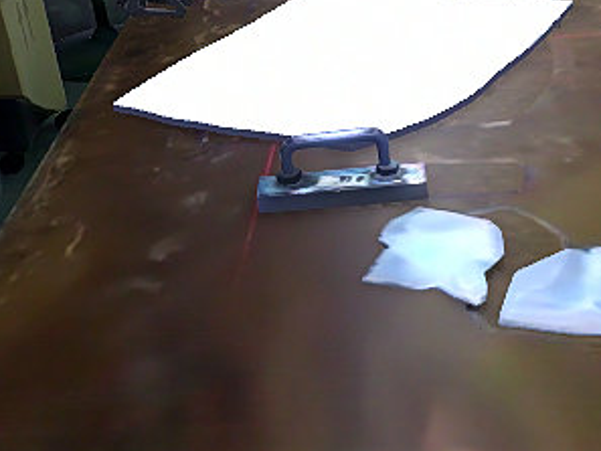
Q: Hey, which is nearer the camera, the surface at [37, 383] or the metal weight at [276, 189]?
A: The surface at [37, 383].
Q: What is the distance between the surface at [11, 243] and the surface at [130, 187], measured point to point?
A: 16.5 cm.
Q: Is the surface at [130, 187] at less than 65 cm from the camera? Write 1 for yes and 0 for no.
A: 0
Q: At what distance from the camera does the small white cloth offcut at [434, 241] appear?
A: 114.6 cm.
